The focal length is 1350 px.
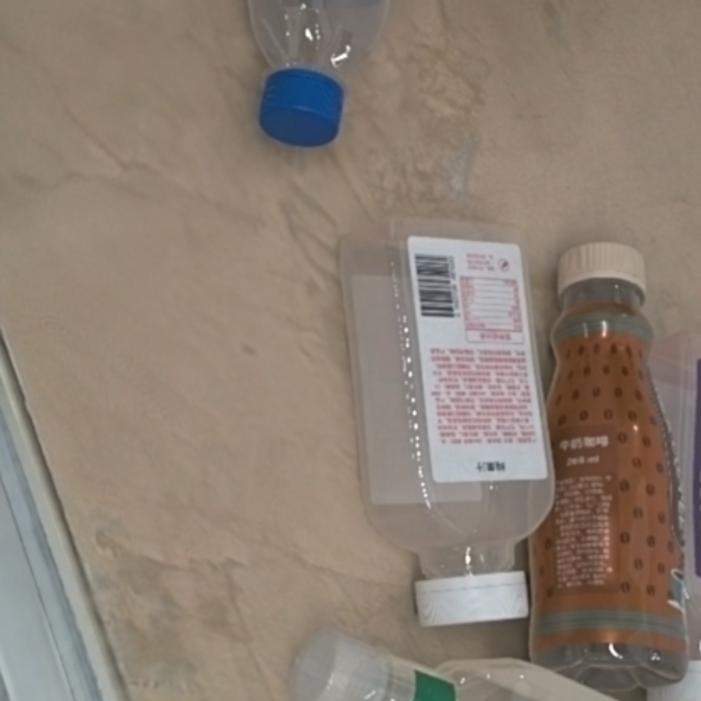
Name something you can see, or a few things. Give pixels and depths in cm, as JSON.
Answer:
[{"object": "clear plastic bottle", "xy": [300, 21], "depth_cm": 49.4}, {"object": "brown plastic bottle", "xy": [613, 431], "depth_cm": 51.8}]

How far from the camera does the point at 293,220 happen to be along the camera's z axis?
0.52m

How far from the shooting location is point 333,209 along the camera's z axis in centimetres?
53.4

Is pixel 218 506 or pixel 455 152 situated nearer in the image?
pixel 218 506

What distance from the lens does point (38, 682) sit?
44.6 cm

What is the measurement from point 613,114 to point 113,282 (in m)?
0.27

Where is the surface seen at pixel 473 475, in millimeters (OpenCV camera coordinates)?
(44, 45, 490)

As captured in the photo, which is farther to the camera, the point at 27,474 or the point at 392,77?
the point at 392,77

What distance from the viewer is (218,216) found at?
0.51 m

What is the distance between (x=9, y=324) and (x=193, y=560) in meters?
0.10

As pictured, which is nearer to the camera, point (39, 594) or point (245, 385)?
point (39, 594)

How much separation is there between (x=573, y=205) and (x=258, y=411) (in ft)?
0.63

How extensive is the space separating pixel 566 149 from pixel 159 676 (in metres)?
0.30

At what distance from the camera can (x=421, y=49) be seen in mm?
576

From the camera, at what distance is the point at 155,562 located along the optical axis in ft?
1.52

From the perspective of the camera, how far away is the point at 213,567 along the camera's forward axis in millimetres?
473

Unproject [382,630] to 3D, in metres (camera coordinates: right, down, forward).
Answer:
(0.012, 0.104, 0.504)

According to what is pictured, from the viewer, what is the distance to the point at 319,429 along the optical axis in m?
0.51
